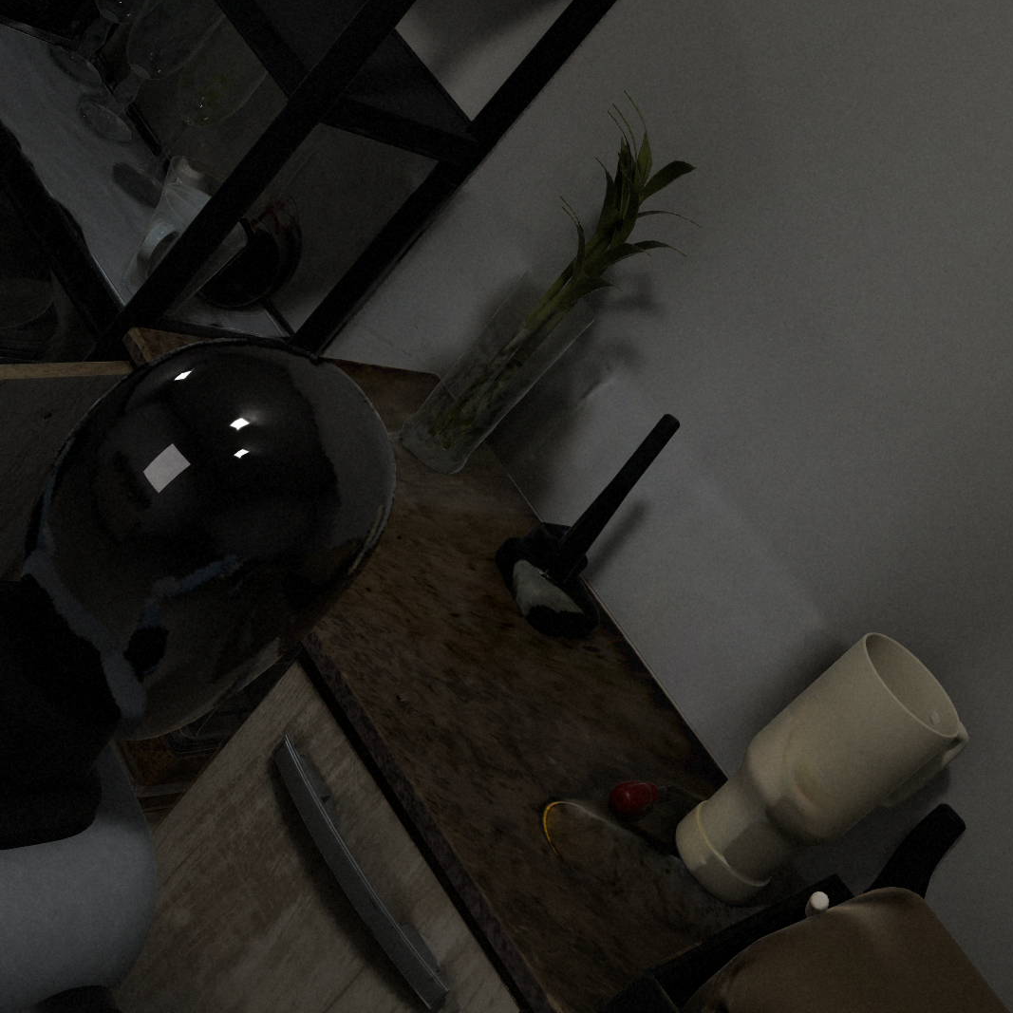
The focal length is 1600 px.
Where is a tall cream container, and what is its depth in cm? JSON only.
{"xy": [880, 735], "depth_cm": 125.7}
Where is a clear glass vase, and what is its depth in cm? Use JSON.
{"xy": [522, 345], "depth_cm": 151.2}
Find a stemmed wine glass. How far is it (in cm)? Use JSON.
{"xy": [218, 69], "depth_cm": 178.2}
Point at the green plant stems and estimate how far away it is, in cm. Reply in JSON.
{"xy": [627, 184], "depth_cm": 148.7}
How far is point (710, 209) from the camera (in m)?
1.59
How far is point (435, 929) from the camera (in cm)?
117.3
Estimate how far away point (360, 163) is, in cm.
183.9
